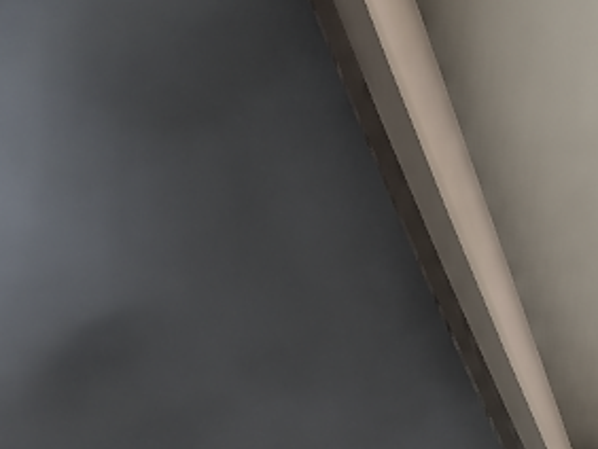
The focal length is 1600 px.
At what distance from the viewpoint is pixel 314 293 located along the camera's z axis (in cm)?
17.9

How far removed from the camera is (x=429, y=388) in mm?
185

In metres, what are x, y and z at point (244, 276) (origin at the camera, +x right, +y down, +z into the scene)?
(-0.006, 0.006, 0.178)

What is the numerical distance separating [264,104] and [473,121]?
2.2cm

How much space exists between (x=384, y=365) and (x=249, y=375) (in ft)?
0.051

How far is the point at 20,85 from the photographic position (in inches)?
6.71

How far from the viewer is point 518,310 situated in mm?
171

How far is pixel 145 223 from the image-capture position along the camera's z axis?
17.6 cm

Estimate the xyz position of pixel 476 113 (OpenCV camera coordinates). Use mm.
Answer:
(18, -11, 166)

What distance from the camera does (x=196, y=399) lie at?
0.612 feet

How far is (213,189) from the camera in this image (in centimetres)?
17.4

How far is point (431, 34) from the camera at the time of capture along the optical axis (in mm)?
162

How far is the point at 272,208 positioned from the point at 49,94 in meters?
0.027

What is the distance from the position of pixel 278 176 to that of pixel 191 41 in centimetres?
1.8

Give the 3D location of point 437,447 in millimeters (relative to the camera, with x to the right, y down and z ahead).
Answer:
(16, 26, 189)

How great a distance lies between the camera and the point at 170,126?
17.1cm

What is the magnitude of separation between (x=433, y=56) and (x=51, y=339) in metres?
0.056
